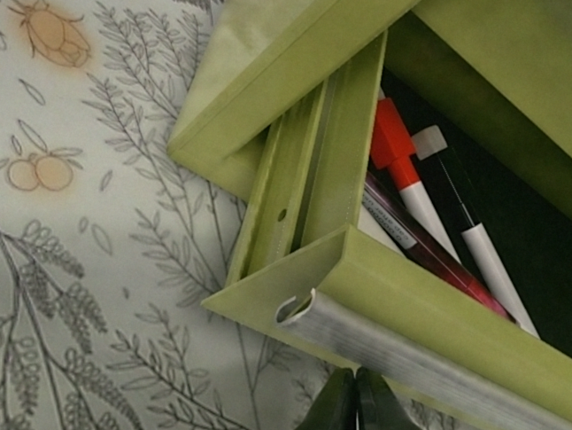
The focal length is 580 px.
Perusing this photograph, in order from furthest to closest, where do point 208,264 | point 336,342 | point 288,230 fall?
point 208,264 > point 288,230 > point 336,342

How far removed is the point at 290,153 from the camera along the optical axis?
0.550ft

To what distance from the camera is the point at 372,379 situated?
131 mm

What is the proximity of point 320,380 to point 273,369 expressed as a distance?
1.9 cm

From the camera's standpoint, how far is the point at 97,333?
0.158 m

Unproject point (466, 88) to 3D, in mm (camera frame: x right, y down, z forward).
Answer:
(77, -54, 244)

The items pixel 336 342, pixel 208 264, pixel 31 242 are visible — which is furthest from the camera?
pixel 208 264

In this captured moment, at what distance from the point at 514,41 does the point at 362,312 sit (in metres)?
0.086

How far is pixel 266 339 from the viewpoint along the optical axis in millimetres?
187

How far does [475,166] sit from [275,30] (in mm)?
145

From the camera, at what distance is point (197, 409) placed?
165 mm

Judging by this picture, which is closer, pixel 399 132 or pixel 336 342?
pixel 336 342

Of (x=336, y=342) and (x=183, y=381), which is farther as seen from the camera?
(x=183, y=381)

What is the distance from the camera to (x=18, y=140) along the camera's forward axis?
0.541ft

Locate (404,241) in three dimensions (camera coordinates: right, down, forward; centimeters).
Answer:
(4.0, 0.9, 19.5)

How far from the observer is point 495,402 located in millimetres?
130

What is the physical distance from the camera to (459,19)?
14.7cm

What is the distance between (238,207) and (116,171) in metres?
0.041

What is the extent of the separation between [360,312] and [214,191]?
0.095m

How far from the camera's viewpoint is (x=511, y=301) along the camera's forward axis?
0.224 m

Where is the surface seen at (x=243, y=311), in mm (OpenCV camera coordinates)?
(-11, 25, 153)

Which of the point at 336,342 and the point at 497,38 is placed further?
the point at 497,38

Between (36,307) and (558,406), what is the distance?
0.133 meters
